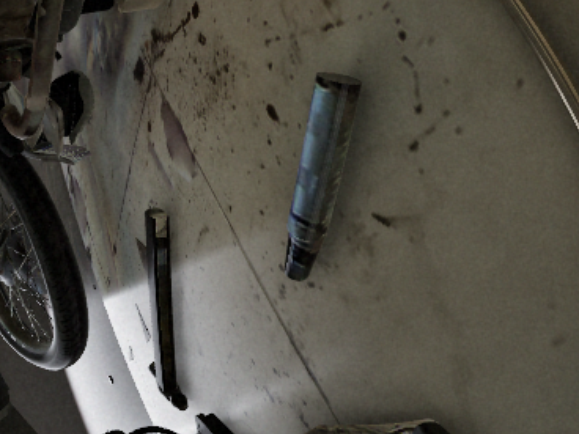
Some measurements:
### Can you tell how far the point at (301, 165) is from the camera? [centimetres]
I'd estimate 25.9 cm.

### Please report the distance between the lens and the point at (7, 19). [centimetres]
Looks like 34.3 cm.

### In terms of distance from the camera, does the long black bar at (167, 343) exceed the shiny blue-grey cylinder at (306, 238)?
yes

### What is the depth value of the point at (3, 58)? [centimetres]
I'd say 38.8 cm.

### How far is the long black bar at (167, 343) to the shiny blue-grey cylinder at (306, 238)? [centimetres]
It's about 38.6 cm.

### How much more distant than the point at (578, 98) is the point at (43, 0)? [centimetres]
Roughly 21.0 cm.

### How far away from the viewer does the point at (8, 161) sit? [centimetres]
66.9 cm or so.

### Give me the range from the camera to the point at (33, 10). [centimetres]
It's about 36.8 cm away.

